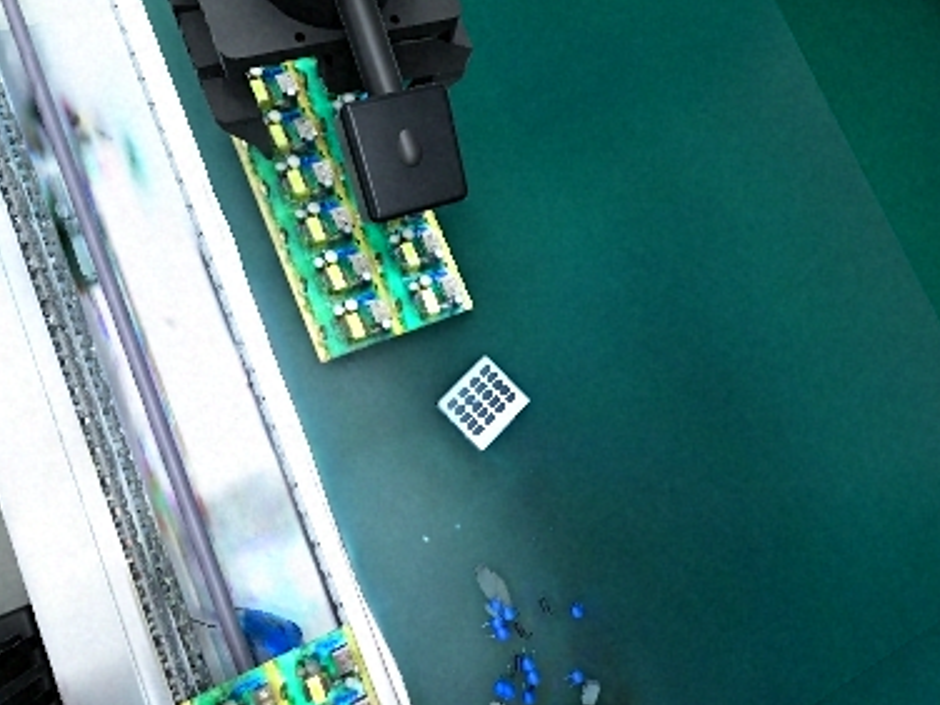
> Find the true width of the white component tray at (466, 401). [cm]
4 centimetres
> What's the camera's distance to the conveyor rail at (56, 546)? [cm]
26 centimetres
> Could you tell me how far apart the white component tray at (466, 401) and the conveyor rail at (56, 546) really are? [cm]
24 centimetres
